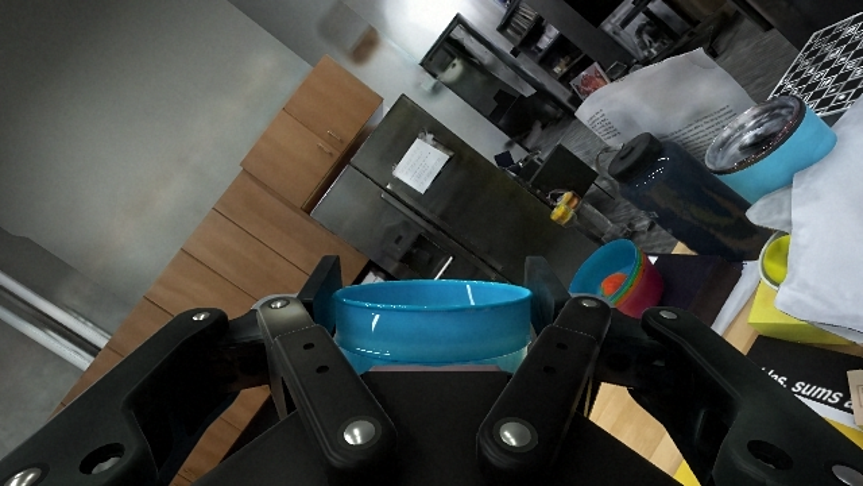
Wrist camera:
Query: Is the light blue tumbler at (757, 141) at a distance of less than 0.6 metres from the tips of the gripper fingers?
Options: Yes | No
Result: Yes
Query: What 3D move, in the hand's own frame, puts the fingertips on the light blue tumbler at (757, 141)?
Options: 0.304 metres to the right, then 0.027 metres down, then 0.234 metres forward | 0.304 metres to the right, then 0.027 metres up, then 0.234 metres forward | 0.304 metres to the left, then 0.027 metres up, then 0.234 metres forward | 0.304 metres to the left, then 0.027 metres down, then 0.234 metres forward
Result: 0.304 metres to the right, then 0.027 metres up, then 0.234 metres forward
